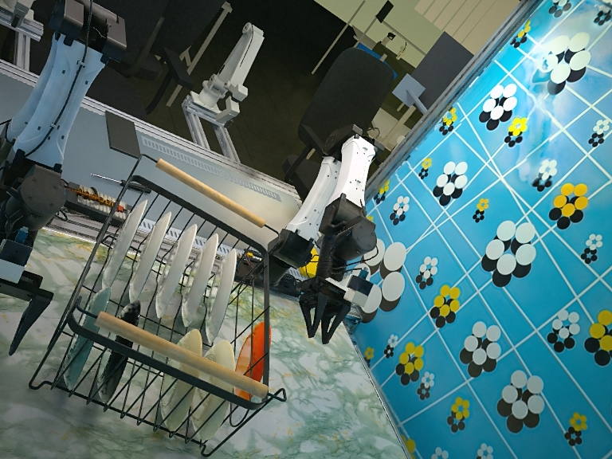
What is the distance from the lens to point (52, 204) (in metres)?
0.776

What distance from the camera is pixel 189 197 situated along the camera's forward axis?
1.497 metres

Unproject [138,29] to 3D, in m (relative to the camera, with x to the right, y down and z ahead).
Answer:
(-0.696, -0.829, 2.456)

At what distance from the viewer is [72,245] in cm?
109.6

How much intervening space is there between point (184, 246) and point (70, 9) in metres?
0.406

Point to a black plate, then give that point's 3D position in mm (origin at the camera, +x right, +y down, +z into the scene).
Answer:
(107, 390), at (-270, 220, 805)

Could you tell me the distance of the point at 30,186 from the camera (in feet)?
2.510

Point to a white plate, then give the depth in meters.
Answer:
(221,303), 1.033 meters

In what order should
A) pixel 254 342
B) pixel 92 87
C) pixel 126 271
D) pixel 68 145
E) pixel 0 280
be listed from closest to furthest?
pixel 0 280, pixel 254 342, pixel 126 271, pixel 68 145, pixel 92 87

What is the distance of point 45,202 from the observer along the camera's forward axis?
2.524 feet

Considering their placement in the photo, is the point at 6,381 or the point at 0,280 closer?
the point at 0,280

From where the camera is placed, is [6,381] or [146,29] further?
[146,29]

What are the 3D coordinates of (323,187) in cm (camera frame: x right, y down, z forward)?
(3.9, -9.5, 134.5)

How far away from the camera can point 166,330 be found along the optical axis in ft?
3.538

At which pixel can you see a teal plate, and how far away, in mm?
[76, 367], 779 mm

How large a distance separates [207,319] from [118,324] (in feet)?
1.188

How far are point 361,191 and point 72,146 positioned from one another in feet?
2.177

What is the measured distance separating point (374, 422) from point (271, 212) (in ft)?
2.304

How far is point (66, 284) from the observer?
1012 mm

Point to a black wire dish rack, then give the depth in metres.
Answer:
(117, 323), 0.724 metres

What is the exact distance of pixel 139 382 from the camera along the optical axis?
948mm
